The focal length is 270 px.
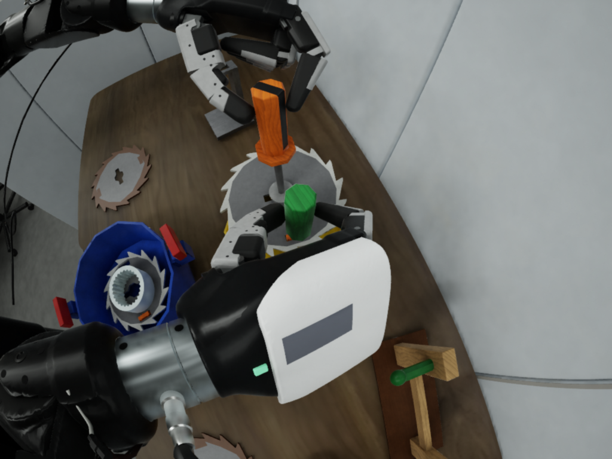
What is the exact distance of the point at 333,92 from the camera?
0.500 metres

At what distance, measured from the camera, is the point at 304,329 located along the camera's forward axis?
0.113m

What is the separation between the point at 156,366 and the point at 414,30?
1.215ft

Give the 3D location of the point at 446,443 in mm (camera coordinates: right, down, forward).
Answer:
(229, 350, 294)

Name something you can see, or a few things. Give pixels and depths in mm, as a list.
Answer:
- white ring (119,294): 331 mm
- small blade (134,259): 366 mm
- rack (417,401): 278 mm

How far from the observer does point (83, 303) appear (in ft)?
0.968

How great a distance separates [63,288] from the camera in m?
1.067

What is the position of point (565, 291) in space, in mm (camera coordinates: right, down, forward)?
(249, 59, 165)

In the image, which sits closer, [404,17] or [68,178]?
[404,17]

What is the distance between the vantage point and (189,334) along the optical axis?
10.9cm

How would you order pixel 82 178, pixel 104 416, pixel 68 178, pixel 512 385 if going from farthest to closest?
pixel 68 178
pixel 82 178
pixel 512 385
pixel 104 416

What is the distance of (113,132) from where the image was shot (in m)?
0.494

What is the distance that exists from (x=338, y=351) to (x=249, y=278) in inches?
2.48

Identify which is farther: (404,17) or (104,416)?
(404,17)

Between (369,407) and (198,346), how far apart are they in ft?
1.093

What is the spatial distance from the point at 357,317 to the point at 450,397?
35.6 cm

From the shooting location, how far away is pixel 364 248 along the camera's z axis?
0.136 metres

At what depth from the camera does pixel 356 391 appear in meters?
0.333
